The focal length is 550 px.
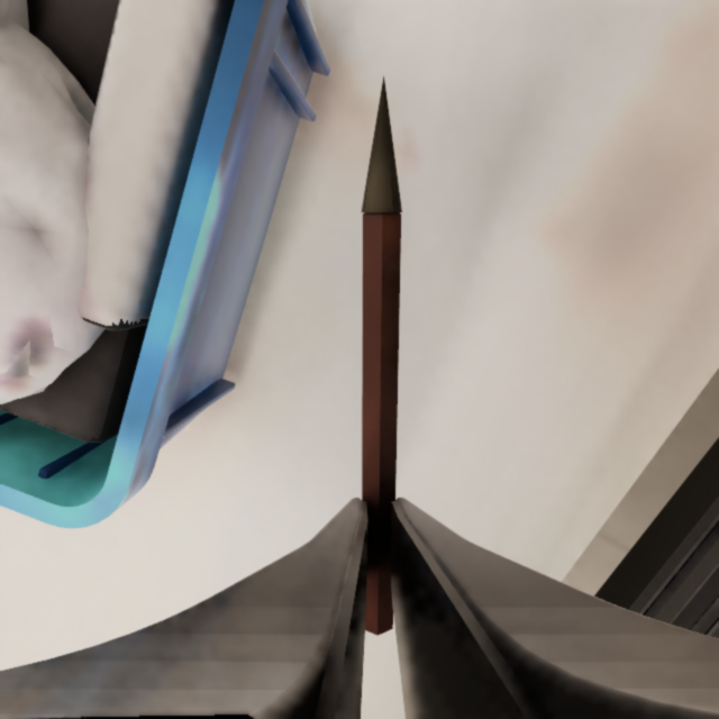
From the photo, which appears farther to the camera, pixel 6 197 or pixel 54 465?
pixel 54 465

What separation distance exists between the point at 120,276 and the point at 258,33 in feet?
0.20

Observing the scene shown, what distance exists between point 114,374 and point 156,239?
43mm

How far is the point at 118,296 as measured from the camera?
12.6cm

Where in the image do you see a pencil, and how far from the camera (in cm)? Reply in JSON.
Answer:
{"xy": [383, 329], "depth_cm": 8.9}

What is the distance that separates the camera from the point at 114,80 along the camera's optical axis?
0.12 m

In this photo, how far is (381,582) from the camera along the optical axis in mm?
101

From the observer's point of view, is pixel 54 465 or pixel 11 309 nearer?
pixel 11 309

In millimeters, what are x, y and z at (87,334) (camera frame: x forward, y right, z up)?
(133, -67, 6)

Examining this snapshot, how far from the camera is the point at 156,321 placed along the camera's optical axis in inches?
5.07

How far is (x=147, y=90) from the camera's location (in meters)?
0.12

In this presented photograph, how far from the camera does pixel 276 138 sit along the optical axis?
178 millimetres

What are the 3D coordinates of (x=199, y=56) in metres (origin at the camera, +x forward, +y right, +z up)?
(0.118, -0.035, 0.065)

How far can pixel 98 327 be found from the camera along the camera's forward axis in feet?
0.45

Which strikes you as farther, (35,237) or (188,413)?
(188,413)

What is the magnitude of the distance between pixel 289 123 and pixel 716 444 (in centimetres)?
20.3

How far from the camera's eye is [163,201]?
0.410ft

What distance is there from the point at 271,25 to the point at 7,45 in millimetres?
56
